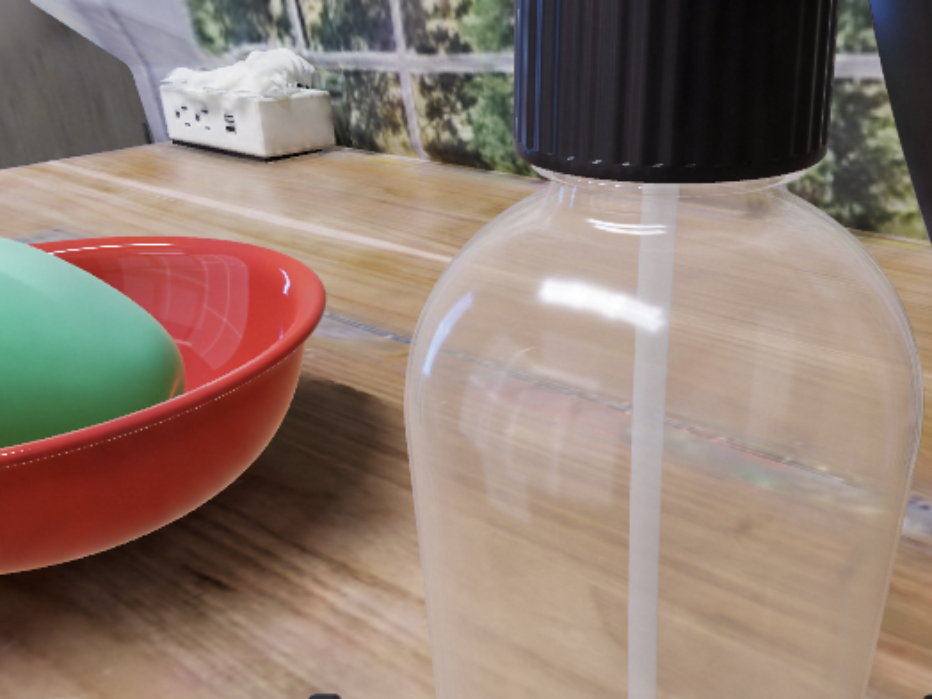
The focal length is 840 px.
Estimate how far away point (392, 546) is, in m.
0.231
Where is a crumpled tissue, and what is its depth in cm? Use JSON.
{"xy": [244, 75], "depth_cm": 66.8}
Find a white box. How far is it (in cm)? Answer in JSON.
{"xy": [289, 120], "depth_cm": 66.8}
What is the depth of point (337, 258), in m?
0.453
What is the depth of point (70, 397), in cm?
21.6
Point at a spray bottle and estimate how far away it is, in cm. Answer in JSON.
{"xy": [619, 354], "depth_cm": 7.5}
